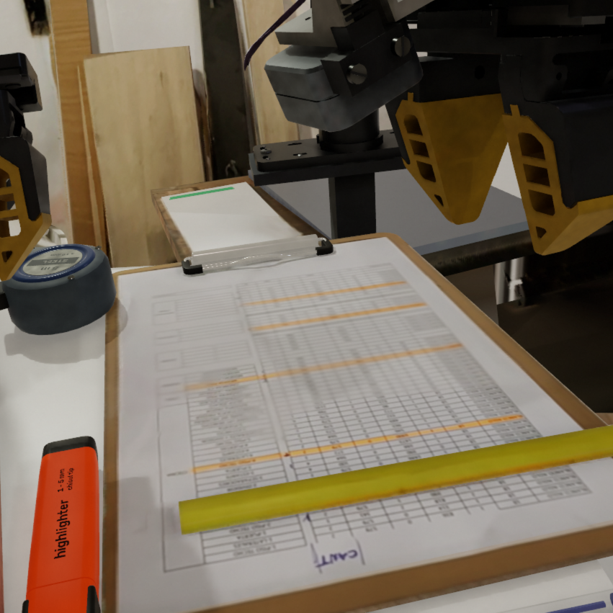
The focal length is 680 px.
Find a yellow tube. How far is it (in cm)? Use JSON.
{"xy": [289, 492], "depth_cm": 27.9}
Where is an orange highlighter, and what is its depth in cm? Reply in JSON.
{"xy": [65, 570], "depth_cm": 24.2}
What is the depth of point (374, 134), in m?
0.683
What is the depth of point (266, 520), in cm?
27.3
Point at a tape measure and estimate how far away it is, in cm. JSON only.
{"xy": [52, 297], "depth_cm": 41.8}
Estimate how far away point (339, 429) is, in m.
0.321
